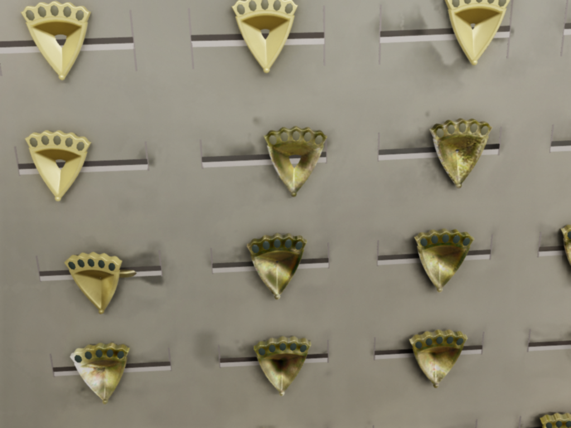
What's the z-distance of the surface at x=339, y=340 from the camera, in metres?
Roughly 0.112 metres from the viewpoint.
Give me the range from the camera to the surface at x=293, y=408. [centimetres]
Looks like 11.6 centimetres.
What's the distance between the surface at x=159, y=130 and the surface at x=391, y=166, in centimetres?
Straight line: 3.7 centimetres.
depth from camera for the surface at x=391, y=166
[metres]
Maybe 0.102 metres.
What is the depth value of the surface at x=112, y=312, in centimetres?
10.7 centimetres.
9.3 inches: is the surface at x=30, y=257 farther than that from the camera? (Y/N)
N
